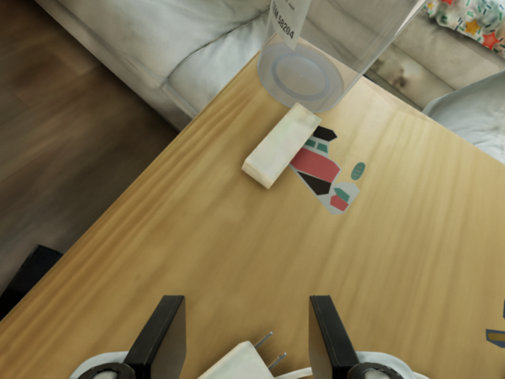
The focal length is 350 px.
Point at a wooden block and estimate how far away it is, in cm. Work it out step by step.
Pixel: (300, 123)
Endpoints: (268, 134), (295, 155)
Size in pixels = sqrt((295 - 268)**2 + (155 - 134)**2) = 34 px
True size ~ 2.6 cm
Distance from the camera = focal length * true size / size in pixels = 350 * 2.6 / 34 = 26.8 cm
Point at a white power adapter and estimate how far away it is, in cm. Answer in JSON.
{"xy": [240, 356], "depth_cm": 17.5}
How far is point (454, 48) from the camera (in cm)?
120.7
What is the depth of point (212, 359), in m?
0.19
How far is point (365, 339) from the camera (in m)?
0.22
